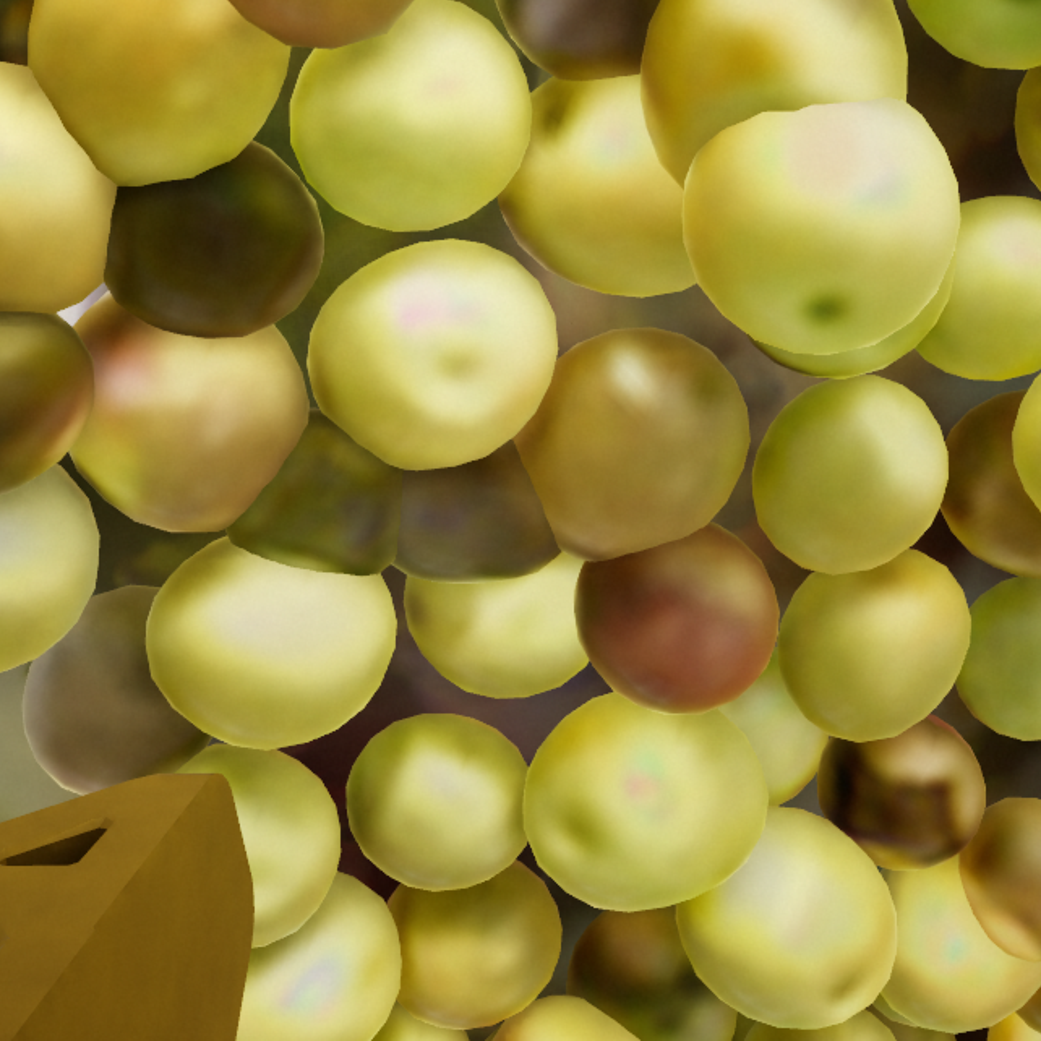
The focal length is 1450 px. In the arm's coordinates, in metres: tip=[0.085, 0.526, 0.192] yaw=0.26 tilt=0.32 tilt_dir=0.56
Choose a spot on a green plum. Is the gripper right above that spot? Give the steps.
Green plum: at (422, 109)
Going straight down, the gripper lands at: (405, 214)
Error right in the picture ≈ 0.003 m
Error up in the picture ≈ 0.017 m
Picture right, in the arm's axes = (cos(yaw), sin(yaw)) = (cos(0.26), sin(0.26)) = (0.966, 0.257)
Picture up, in the arm's axes = (-sin(yaw), cos(yaw)) = (-0.257, 0.966)
Move = error right × picture right + error up × picture up = 0.003 × (0.966, 0.257) + 0.017 × (-0.257, 0.966) = (-0.001, 0.017) m
New position = tip + move = (0.085, 0.526) + (-0.001, 0.017) = (0.084, 0.543) m
Distance to move = √((-0.001)² + 0.017²) = 0.017 m
Lined up (within 0.02 m)? 0.017 < 0.02, so yes
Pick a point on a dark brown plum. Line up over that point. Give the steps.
Dark brown plum: at (201, 276)
Going straight down, the gripper lands at: (405, 214)
Error right in the picture ≈ -0.030 m
Error up in the picture ≈ -0.004 m
Picture right, in the arm's axes = (cos(yaw), sin(yaw)) = (cos(0.26), sin(0.26)) = (0.966, 0.257)
Picture up, in the arm's axes = (-sin(yaw), cos(yaw)) = (-0.257, 0.966)
Move = error right × picture right + error up × picture up = -0.030 × (0.966, 0.257) + (-0.004) × (-0.257, 0.966) = (-0.028, -0.012) m
New position = tip + move = (0.085, 0.526) + (-0.028, -0.012) = (0.057, 0.514) m
Distance to move = √((-0.028)² + (-0.012)²) = 0.030 m
Lined up already (within 0.02 m)? 0.030 ≥ 0.02, so no
